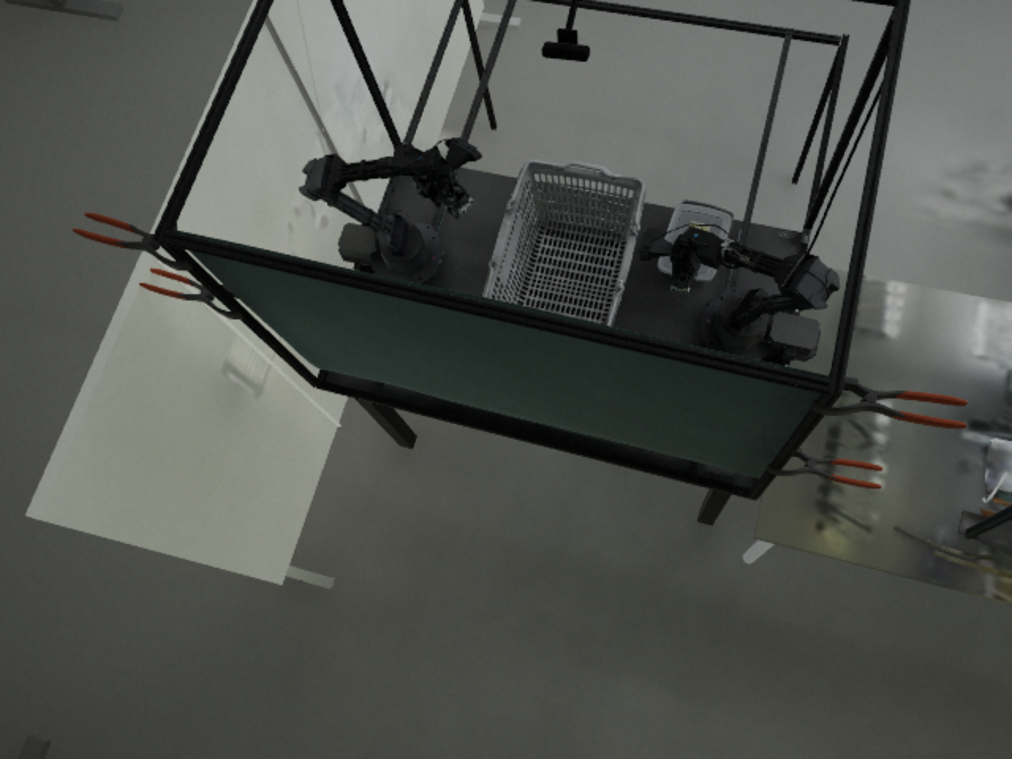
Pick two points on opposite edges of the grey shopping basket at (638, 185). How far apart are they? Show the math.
Actual size: about 34.1 cm
Edge pixels: (503, 221), (632, 253)
Size in the image = sqrt((632 - 503)^2 + (253 - 221)^2) = 133 px
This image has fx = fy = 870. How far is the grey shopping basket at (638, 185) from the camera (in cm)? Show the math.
Distance = focal length * actual size / size in the image = 870 * 34.1 / 133 = 223.1 cm
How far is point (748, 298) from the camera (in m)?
2.154
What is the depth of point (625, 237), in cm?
241.7
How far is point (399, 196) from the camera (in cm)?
257.0
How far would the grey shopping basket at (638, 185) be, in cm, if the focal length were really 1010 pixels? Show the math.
Distance = focal length * actual size / size in the image = 1010 * 34.1 / 133 = 259.0 cm
